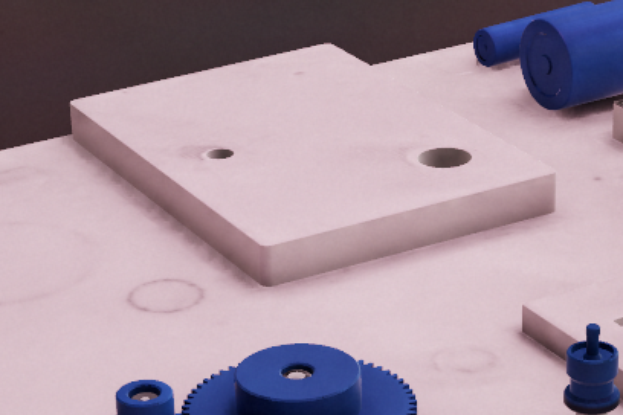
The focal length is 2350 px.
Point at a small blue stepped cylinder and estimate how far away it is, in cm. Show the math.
Position in the image: (590, 368)
Endpoints: (591, 323), (591, 414)
Size in the image = 414 - 323 = 91 px
Actual size ≈ 2.4 cm
Distance = focal length * actual size / size in the image = 2350 * 2.4 / 91 = 62.0 cm
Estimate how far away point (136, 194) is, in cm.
78.4
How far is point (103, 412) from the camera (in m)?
0.65
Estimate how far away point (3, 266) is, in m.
0.74
